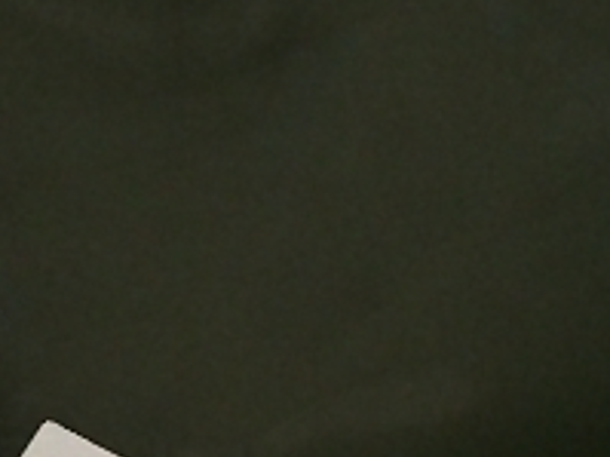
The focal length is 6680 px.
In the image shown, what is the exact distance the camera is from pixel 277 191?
2.854 ft

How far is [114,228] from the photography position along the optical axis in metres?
0.86

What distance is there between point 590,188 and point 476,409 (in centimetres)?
4.4

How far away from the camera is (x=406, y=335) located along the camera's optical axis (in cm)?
84.6

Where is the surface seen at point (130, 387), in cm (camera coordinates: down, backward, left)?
(2.0, -83.5, 2.2)

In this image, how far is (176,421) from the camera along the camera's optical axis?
2.734ft

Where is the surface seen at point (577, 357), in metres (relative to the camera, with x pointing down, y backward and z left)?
(0.016, -0.850, -0.035)

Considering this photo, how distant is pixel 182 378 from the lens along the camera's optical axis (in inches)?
33.00

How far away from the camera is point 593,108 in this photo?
34.64 inches

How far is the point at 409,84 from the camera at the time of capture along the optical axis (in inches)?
34.68

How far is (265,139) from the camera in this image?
2.898 ft

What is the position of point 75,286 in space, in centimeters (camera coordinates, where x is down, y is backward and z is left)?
(0.7, -85.2, 2.9)

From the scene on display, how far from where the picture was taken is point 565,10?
0.91 metres
